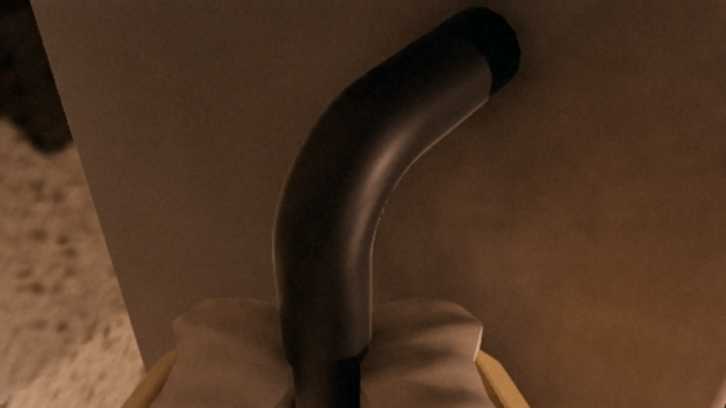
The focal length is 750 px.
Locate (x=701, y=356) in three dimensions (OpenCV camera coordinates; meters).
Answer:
(0.040, 0.018, 0.089)

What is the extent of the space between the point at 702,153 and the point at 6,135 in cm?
64.1

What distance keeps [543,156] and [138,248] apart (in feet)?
0.389

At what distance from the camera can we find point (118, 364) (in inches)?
33.54

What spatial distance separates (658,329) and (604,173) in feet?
0.071

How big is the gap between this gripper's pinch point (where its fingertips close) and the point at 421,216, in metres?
0.022

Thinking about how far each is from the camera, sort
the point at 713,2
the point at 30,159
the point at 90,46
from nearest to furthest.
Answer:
the point at 713,2
the point at 90,46
the point at 30,159

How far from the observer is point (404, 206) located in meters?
0.109

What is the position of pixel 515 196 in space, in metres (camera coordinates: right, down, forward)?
(0.019, -0.001, 0.094)

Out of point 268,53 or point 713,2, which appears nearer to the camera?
point 713,2

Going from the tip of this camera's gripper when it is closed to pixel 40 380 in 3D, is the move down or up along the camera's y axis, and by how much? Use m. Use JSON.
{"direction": "down", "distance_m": 0.161}

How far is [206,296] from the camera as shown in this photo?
0.553ft

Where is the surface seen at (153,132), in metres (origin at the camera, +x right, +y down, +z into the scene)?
(-0.040, -0.014, 0.144)

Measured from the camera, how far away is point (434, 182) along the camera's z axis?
0.102 m

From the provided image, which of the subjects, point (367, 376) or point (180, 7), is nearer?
point (367, 376)

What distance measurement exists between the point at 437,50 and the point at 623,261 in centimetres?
3.5

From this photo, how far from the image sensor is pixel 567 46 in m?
0.079

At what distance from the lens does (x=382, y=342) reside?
8.2 centimetres

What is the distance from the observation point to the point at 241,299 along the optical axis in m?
0.091

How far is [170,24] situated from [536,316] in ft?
0.241

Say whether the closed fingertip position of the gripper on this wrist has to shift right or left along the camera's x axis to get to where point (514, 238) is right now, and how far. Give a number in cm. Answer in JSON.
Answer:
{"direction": "right", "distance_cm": 2.4}

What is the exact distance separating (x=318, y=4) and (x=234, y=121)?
33 millimetres

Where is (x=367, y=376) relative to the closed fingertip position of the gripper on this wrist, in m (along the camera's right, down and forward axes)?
(0.005, -0.001, -0.027)

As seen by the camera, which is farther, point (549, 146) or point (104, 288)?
point (104, 288)

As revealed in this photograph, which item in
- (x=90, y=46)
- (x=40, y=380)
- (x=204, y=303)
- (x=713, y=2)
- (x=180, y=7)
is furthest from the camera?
(x=40, y=380)

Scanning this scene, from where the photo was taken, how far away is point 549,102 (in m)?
0.084

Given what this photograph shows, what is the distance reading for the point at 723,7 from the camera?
67 millimetres
